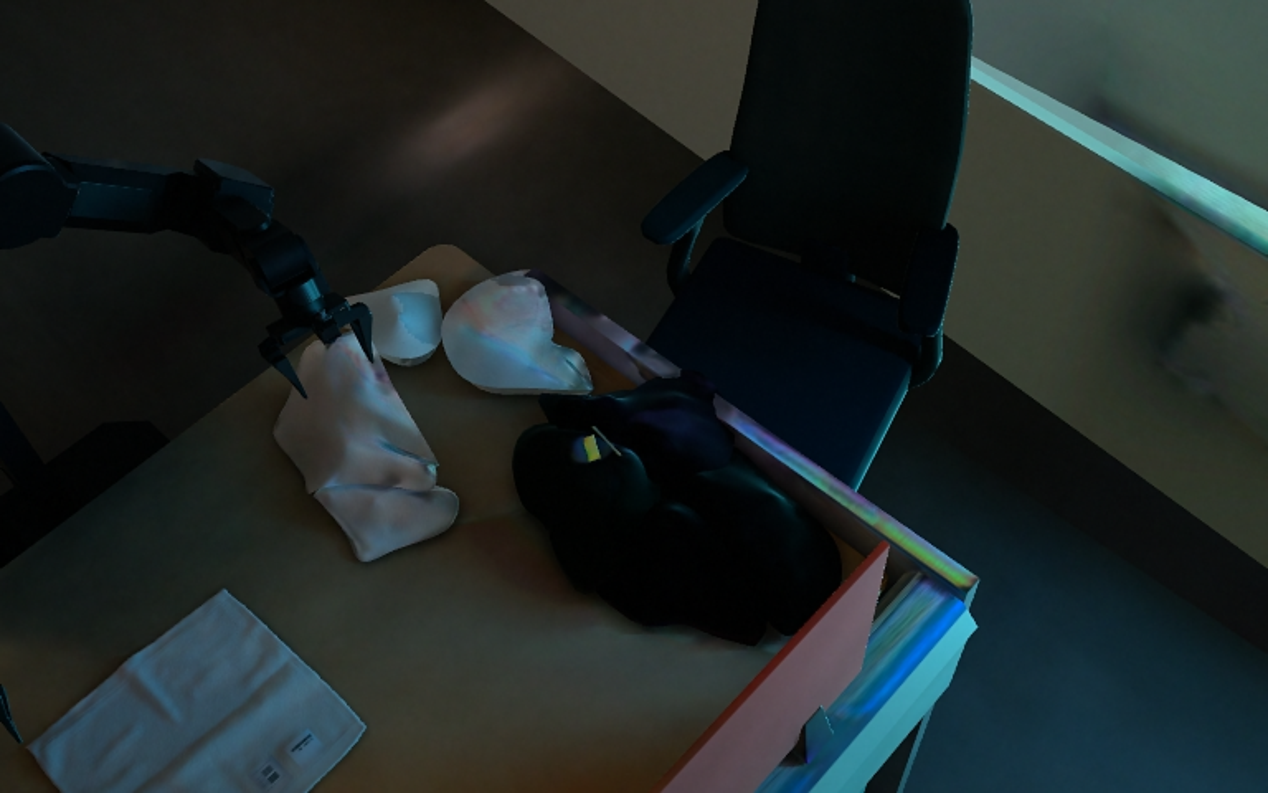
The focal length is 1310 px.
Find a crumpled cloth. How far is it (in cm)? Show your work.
Location: (339, 453)
Edge pixels: (304, 477), (412, 418)
Size in the image = √((412 - 304)² + (477 - 418)²) = 123 px
Actual size ≈ 18.0 cm
Distance = focal length · actual size / size in the image = 1310 · 18.0 / 123 = 191.7 cm
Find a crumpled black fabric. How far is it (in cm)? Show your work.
Location: (677, 580)
Edge pixels: (630, 544), (764, 634)
Size in the image = √((764 - 630)² + (634 - 544)²) = 161 px
Actual size ≈ 20.5 cm
Distance = focal length · actual size / size in the image = 1310 · 20.5 / 161 = 166.8 cm
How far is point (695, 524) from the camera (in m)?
1.685
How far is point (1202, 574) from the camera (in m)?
2.553
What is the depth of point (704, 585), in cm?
167.8
